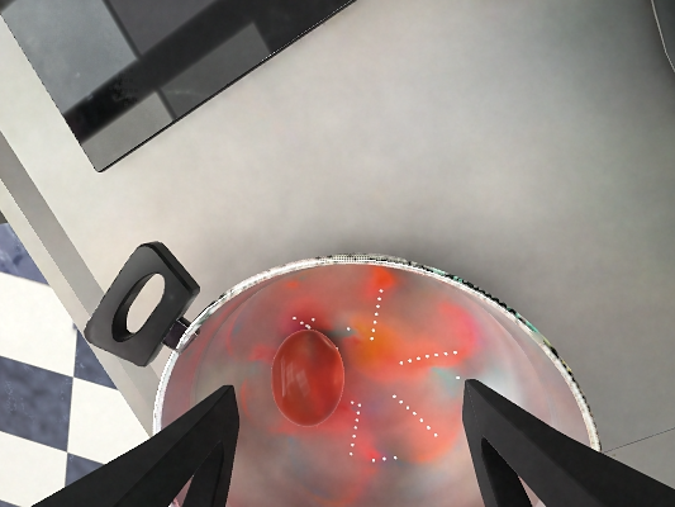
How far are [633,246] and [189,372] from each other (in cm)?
33.0

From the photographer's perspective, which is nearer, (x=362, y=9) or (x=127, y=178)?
(x=362, y=9)

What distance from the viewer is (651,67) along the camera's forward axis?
28.4cm

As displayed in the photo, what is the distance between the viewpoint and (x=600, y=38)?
0.930ft

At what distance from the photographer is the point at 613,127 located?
294 millimetres

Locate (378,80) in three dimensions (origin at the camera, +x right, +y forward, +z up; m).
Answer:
(0.030, 0.302, 0.130)

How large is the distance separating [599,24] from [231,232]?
310 mm

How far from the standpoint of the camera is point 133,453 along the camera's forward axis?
71 mm

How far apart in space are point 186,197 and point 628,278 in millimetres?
359

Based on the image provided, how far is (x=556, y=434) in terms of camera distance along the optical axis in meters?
0.075

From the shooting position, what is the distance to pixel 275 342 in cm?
31.4

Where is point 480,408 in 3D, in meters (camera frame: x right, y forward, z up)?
(0.034, 0.097, -0.037)

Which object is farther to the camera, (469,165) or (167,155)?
(167,155)

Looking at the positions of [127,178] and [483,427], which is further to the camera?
[127,178]

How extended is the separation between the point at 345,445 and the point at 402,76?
295 millimetres

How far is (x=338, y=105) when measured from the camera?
0.308 metres

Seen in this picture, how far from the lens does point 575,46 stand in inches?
11.25
